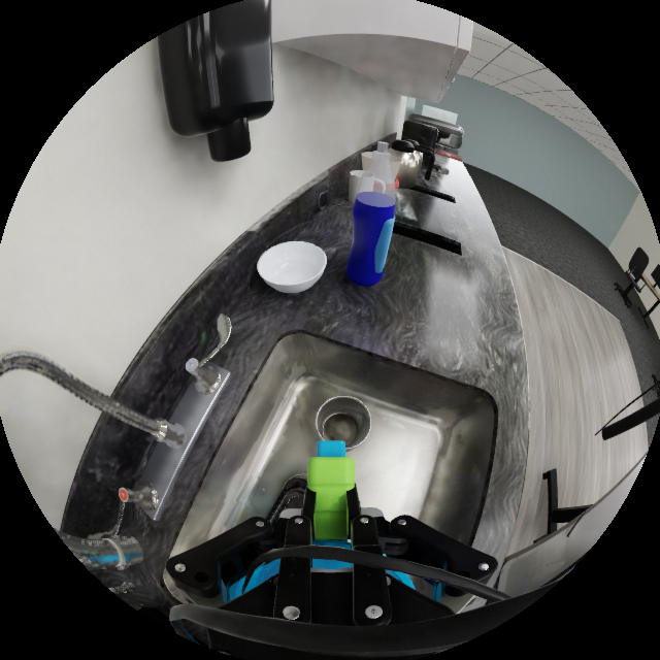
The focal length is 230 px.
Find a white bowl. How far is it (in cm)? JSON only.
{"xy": [290, 270], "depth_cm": 46.8}
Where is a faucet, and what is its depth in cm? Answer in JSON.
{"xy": [150, 499], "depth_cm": 19.3}
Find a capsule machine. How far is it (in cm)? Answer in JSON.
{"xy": [423, 131], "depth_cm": 82.8}
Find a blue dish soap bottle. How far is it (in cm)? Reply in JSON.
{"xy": [362, 263], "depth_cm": 40.9}
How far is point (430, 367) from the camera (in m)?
0.354
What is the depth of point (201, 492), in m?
0.249
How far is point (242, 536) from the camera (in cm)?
7.1
